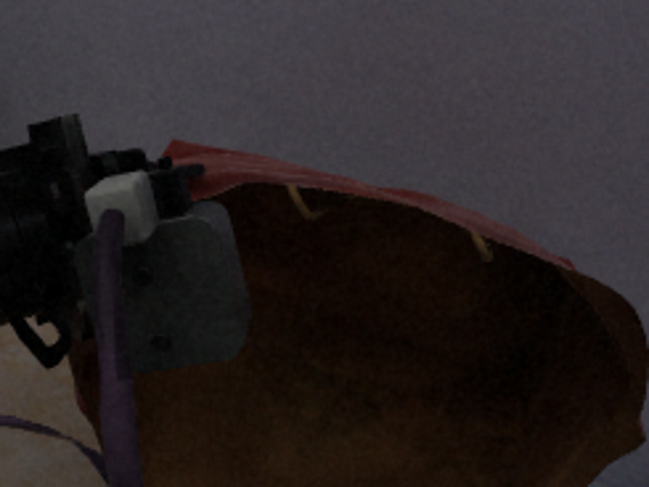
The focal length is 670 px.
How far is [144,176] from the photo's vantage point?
0.17 metres

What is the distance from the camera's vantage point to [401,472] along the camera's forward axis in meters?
0.48

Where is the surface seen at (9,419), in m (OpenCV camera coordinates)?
(-0.074, 0.041, 0.146)

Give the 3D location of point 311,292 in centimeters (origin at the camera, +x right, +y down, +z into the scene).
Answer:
(-1.8, 4.1, 57.5)

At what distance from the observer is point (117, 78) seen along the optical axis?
0.67m

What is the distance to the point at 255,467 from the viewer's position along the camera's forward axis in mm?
465

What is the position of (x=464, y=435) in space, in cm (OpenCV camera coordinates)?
(9.1, 13.4, 50.4)

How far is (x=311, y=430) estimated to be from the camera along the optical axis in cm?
49.7

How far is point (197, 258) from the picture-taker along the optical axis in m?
0.18

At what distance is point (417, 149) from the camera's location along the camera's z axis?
2.060ft

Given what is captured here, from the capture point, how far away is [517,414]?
1.738ft

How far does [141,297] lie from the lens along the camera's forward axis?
0.18 m
